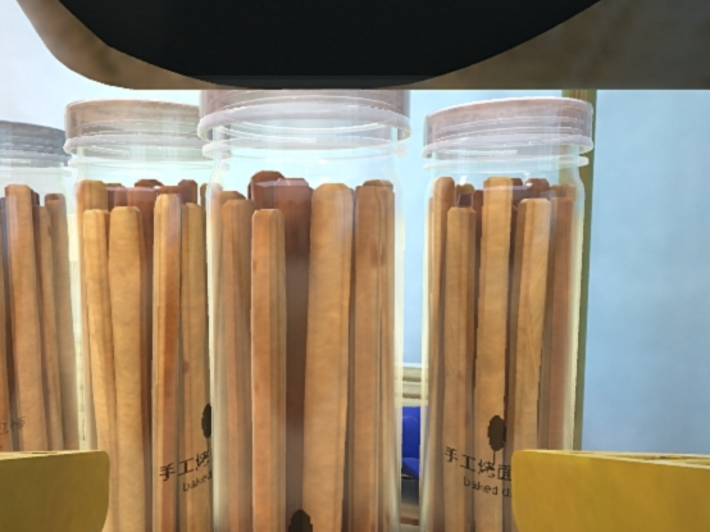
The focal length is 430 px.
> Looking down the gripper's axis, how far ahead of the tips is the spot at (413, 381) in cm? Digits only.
34.0
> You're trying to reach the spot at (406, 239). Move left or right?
right
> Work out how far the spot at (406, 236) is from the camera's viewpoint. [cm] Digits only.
47.9
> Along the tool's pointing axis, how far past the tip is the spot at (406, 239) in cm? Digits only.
39.0
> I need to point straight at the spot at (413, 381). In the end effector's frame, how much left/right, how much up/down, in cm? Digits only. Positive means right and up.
10.1, -7.8
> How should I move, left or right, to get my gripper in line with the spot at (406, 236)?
right
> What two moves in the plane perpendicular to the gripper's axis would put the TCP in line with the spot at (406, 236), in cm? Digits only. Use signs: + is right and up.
10.7, 6.8
